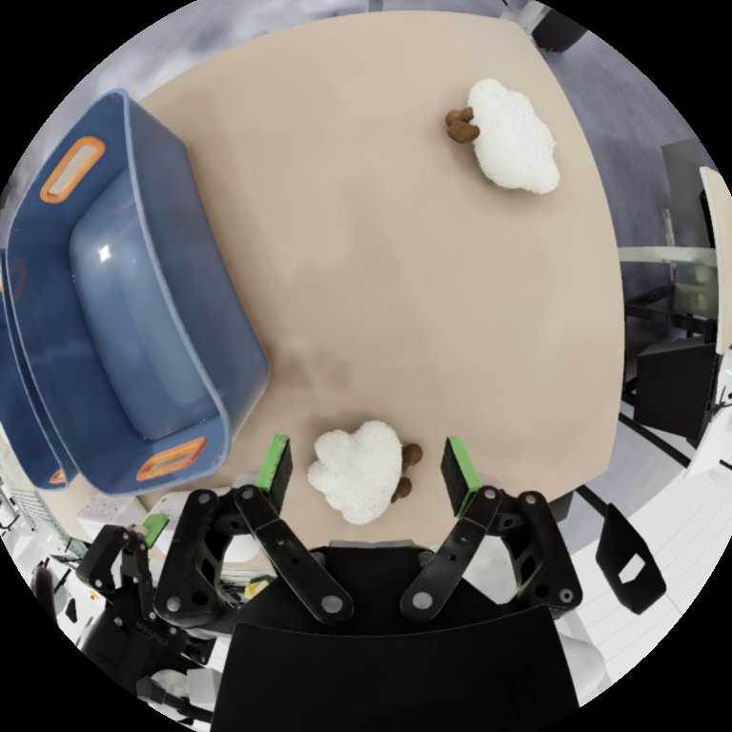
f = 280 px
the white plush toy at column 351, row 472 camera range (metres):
0.20
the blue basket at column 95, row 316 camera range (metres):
0.18
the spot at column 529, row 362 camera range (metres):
0.22
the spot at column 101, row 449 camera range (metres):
0.17
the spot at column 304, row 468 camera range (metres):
0.24
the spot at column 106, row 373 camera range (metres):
0.20
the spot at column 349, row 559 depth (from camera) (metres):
0.08
